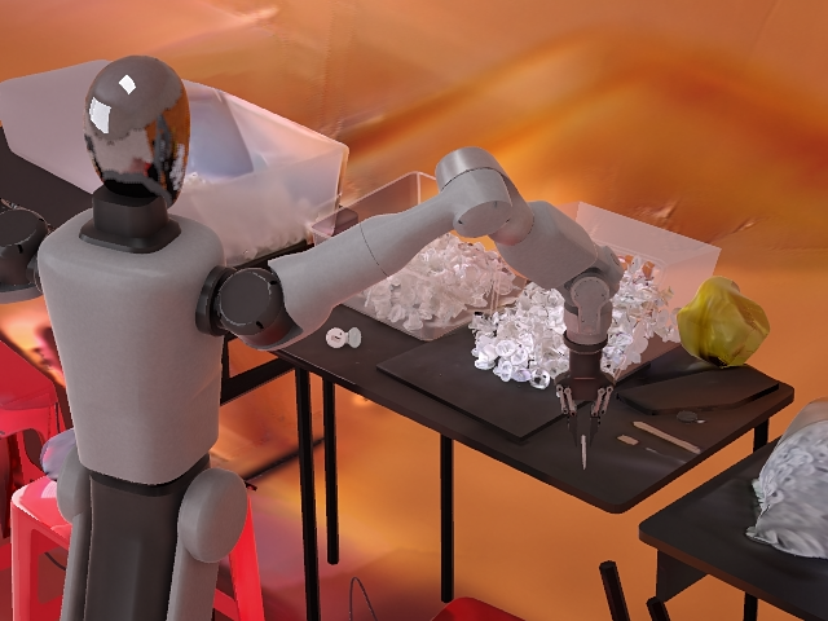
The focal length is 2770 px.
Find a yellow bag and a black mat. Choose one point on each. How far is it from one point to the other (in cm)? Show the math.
Yellow bag: pixel (732, 339), depth ≈ 456.7 cm
Black mat: pixel (475, 399), depth ≈ 451.5 cm
Offset across the image ≈ 43.6 cm
Depth offset = 456.7 - 451.5 = 5.2 cm
Distance = √(offset across the image² + depth offset²) = √(43.6² + 5.2²) = 43.9 cm
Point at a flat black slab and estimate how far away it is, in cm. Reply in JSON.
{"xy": [731, 379], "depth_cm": 456.0}
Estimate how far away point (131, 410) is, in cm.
403.4
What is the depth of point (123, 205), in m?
3.945
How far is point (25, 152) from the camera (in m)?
5.368
